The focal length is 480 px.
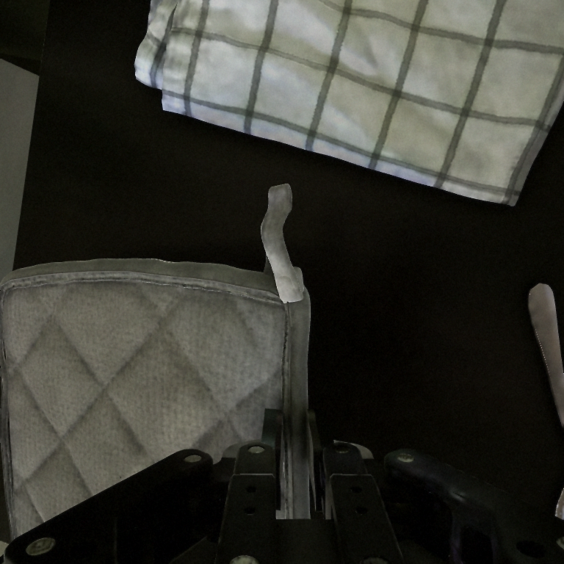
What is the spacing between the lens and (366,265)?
29.2cm

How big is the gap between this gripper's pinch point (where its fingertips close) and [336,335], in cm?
11.5

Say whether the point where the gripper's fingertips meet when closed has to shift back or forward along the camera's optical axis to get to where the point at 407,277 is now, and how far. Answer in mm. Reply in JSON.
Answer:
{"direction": "forward", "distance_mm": 95}

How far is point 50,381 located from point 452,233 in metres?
0.24

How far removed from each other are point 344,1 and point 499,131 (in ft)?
0.36

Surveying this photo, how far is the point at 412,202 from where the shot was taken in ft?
0.93

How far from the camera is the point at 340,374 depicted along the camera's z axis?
30.3 centimetres

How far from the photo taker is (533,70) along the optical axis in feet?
0.81

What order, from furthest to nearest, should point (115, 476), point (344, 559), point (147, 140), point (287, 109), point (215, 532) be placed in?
1. point (147, 140)
2. point (287, 109)
3. point (115, 476)
4. point (215, 532)
5. point (344, 559)

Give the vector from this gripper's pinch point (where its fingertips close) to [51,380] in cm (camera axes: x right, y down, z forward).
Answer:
(-13.4, -0.6, 7.3)

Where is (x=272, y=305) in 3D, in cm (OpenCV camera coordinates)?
(-0.4, 1.0, 19.2)

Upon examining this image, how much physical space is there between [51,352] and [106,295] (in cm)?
5.7

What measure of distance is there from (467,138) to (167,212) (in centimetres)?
18.7

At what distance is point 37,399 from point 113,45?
0.740ft

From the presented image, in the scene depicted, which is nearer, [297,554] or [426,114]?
[297,554]

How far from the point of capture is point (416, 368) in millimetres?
293

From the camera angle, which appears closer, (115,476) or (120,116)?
(115,476)

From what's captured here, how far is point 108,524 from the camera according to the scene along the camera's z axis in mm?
110

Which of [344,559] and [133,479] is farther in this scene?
[133,479]

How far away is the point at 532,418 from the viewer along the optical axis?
28.3 centimetres

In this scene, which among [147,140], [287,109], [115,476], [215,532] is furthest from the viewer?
[147,140]

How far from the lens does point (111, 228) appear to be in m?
0.32

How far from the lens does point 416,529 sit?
13.8cm

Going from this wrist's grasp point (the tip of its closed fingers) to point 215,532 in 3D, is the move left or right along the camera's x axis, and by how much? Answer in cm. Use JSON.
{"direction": "left", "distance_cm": 2.1}

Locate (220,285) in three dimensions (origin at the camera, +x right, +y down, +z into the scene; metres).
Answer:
(-0.026, 0.001, 0.203)

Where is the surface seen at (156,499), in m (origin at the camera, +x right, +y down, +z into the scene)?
(-0.033, 0.058, 0.126)

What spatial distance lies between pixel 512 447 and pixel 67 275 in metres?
0.27
